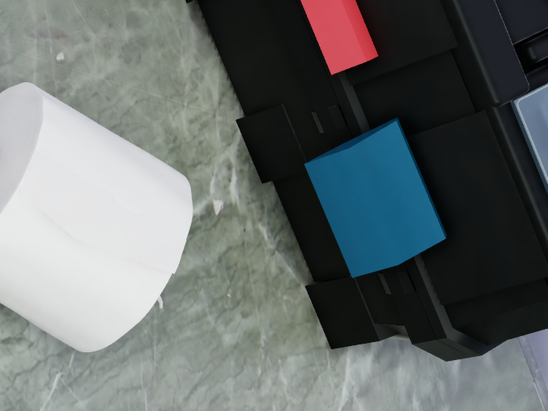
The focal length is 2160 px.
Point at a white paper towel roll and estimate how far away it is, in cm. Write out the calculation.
Pixel: (30, 182)
Edges: (6, 306), (111, 131)
Size in the image = √((111 - 6)² + (306 - 131)²) = 204 px
True size ≈ 10.7 cm
Distance from the camera = focal length × true size / size in the image = 2160 × 10.7 / 204 = 113.3 cm
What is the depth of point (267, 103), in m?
1.279
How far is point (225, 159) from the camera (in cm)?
129.7
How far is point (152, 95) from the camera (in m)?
1.275
